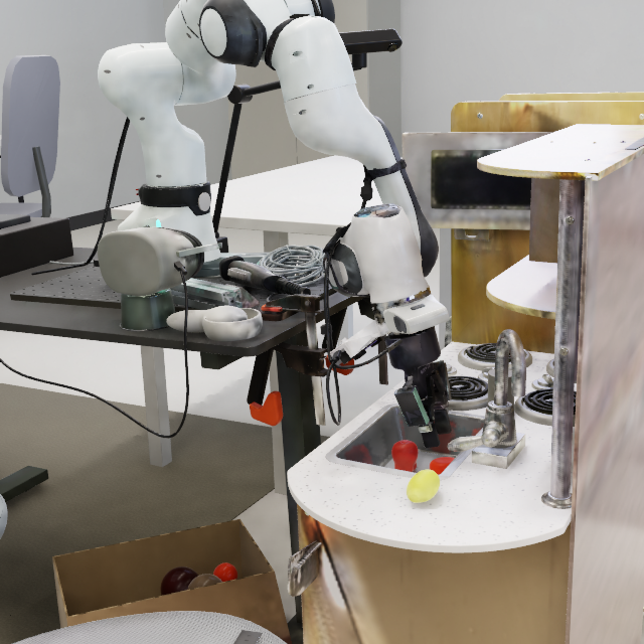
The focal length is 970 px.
Which is the far one, the black handheld connector at <258, 276> or the faucet at <518, 371>?
=> The black handheld connector.
distance the coiled grey cable at <300, 268> and the yellow toy lemon at <422, 482>
No need to be exact. Write numbers in words.
=> Sixty-three centimetres.
Less than 300 centimetres between the lens and the coiled grey cable at <300, 268>? (Y/N)
=> Y.
Camera distance of the white hand controller at <234, 319>? No need to be exact. Write numbers in words.
=> One hundred forty-eight centimetres.
Find the distance between the yellow toy lemon at <422, 482> and the camera. No need to be exact. Write numbers in words.
=> One hundred twenty-two centimetres.
Say which is nearer to the lens: the spot at pixel <32, 316> or the tap lever at <490, 440>.
=> The tap lever at <490, 440>.
Give me the depth of the spot at pixel <634, 171>. No need to be exact. Write numbers in words.
=> One hundred twenty-nine centimetres.
How far off is the spot at pixel <196, 394> from whoever took this picture? No need to be exact. Write numbers in words.
=> Three hundred twenty-six centimetres.
